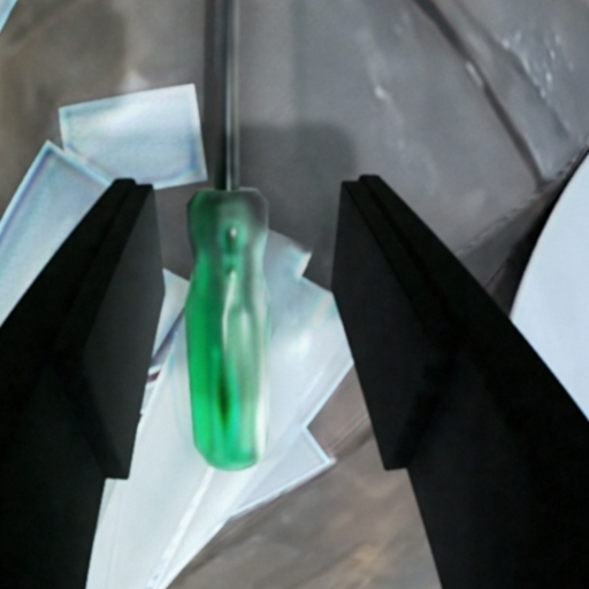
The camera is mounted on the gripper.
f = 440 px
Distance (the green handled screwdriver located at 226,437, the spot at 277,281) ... 4.1 centimeters.
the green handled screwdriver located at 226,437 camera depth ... 10.2 centimeters.
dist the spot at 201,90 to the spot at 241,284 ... 4.6 centimeters.
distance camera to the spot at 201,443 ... 10.7 centimeters.
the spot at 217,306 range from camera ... 9.2 centimeters.
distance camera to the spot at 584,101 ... 12.8 centimeters.
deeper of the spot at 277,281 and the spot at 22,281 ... The spot at 277,281.
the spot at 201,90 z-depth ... 9.2 centimeters.
